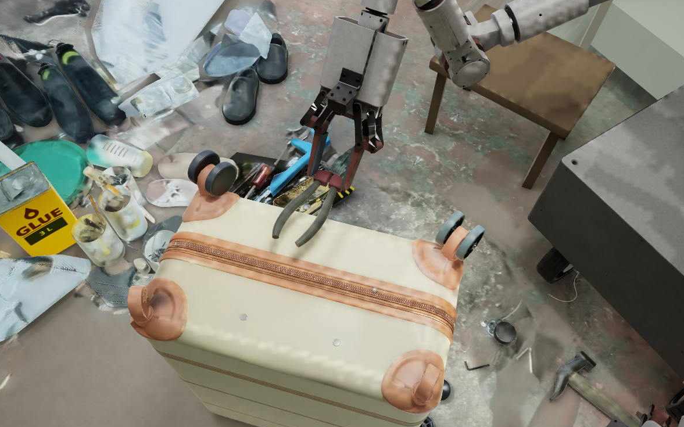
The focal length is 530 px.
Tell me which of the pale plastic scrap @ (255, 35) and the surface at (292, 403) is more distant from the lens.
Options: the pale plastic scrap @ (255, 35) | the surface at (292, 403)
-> the pale plastic scrap @ (255, 35)
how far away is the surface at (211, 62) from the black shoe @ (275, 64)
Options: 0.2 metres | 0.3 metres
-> 0.2 metres
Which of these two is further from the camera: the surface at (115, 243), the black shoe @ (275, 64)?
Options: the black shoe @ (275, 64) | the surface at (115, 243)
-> the black shoe @ (275, 64)
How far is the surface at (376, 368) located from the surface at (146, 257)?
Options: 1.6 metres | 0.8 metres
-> 0.8 metres
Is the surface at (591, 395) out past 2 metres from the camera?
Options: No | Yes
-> No
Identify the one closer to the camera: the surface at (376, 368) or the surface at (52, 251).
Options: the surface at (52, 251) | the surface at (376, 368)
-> the surface at (376, 368)
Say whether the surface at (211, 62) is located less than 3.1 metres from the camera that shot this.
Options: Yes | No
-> Yes
